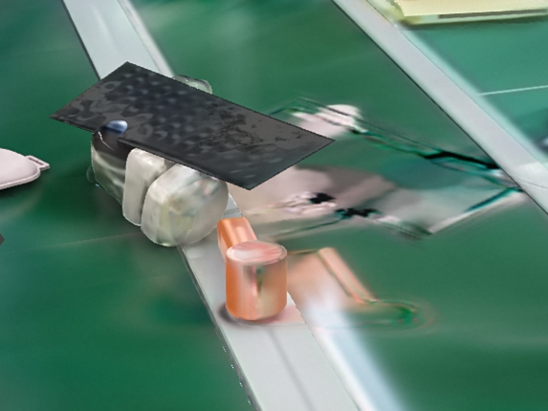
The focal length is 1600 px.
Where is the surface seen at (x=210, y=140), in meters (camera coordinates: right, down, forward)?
(-0.063, -0.064, 1.598)

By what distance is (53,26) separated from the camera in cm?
220.3

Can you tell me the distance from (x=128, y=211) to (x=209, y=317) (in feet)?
0.744

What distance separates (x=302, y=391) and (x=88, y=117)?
1.629ft

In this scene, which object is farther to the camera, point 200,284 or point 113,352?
point 200,284

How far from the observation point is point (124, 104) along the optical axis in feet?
5.538

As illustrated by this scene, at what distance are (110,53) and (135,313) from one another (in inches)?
28.58

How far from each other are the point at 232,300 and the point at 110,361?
12.5 cm

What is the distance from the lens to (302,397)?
4.262 feet

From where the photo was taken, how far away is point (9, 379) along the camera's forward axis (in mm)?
1339

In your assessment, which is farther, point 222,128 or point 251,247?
point 222,128

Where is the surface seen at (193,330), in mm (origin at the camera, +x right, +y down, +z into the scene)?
(-70, 109, 1404)

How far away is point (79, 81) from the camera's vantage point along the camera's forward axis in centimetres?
199.5

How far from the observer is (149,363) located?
53.30 inches

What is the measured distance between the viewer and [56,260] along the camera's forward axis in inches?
60.63

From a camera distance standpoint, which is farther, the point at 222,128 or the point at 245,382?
the point at 222,128

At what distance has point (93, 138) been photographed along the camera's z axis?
1.633 metres
